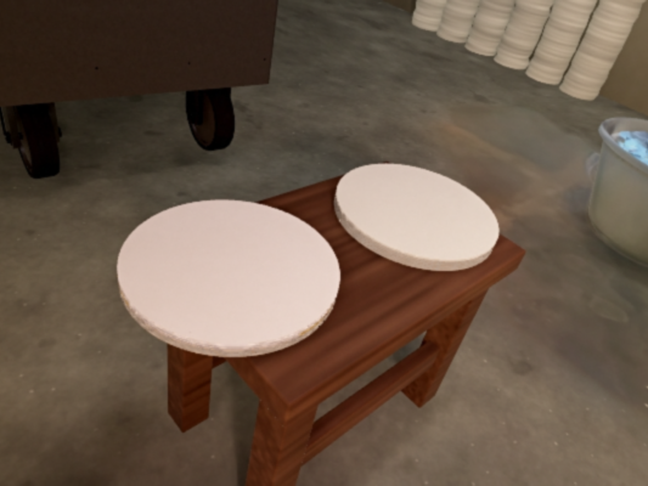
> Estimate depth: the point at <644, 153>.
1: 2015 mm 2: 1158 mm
2: 1158 mm
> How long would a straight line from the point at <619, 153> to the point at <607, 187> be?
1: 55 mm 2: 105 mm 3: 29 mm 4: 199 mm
2: 105 mm
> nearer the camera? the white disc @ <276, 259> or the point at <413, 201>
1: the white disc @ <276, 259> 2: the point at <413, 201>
1: the white disc @ <276, 259>
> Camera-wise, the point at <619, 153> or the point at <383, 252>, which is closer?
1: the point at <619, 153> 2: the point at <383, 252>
2: the point at <383, 252>
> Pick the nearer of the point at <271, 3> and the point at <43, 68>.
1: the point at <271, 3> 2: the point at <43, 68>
2: the point at <43, 68>
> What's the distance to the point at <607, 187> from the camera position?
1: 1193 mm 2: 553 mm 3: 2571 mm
1: 1193 mm
